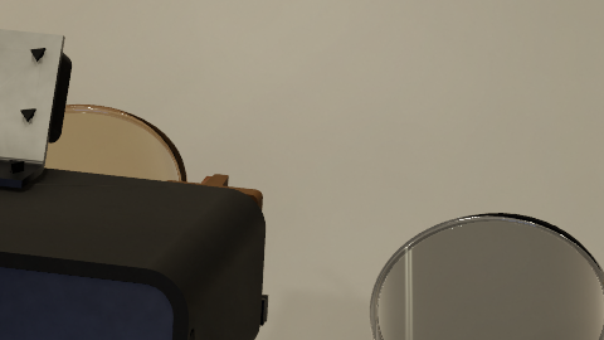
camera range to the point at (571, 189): 88.7 cm
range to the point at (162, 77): 93.6 cm
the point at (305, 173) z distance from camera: 90.1 cm
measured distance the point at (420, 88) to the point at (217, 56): 7.6 cm
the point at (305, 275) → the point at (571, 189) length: 9.7 cm
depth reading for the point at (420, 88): 92.3 cm
